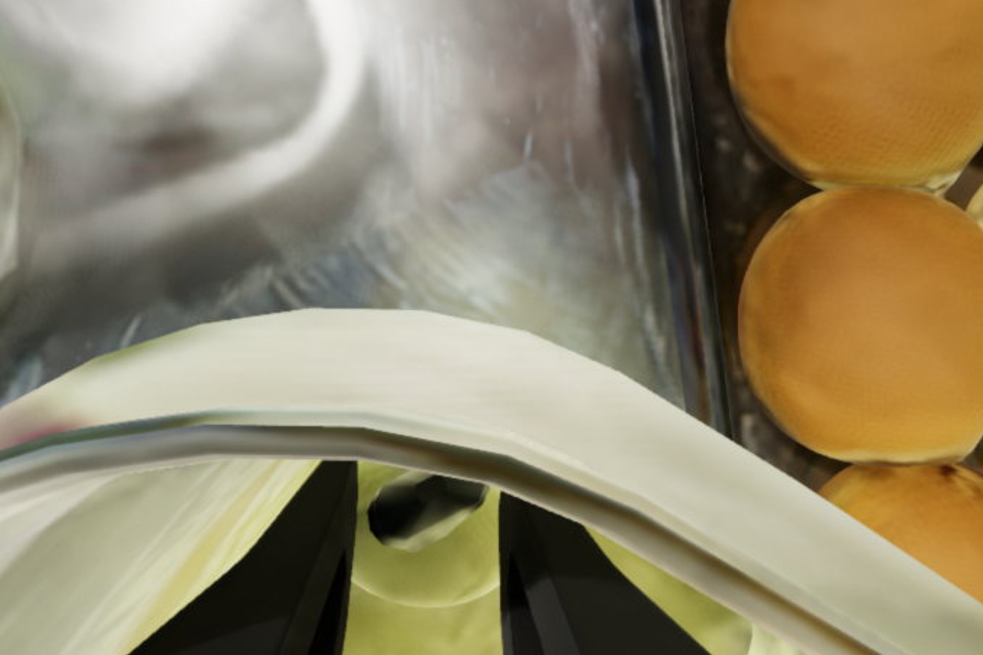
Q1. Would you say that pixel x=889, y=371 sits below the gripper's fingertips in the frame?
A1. no

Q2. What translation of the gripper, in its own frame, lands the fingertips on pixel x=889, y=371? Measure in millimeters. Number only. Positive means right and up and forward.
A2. 124, -39, 75

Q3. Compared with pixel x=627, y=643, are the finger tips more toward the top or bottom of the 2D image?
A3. top

